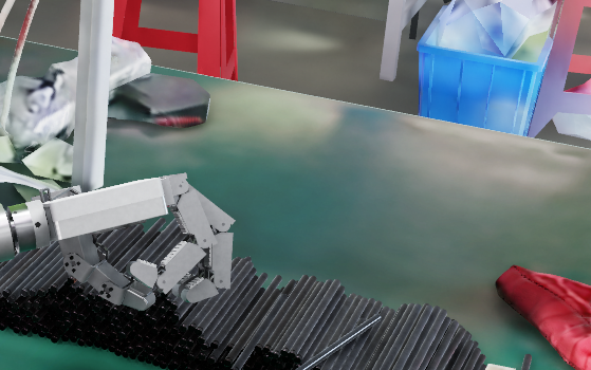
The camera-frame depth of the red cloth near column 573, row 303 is 1.87m.
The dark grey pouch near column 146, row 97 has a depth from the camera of 2.33m.
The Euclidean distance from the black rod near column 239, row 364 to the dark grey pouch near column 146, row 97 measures 0.79m.
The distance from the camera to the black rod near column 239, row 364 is 1.61m.
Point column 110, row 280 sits 1.56m from the camera.
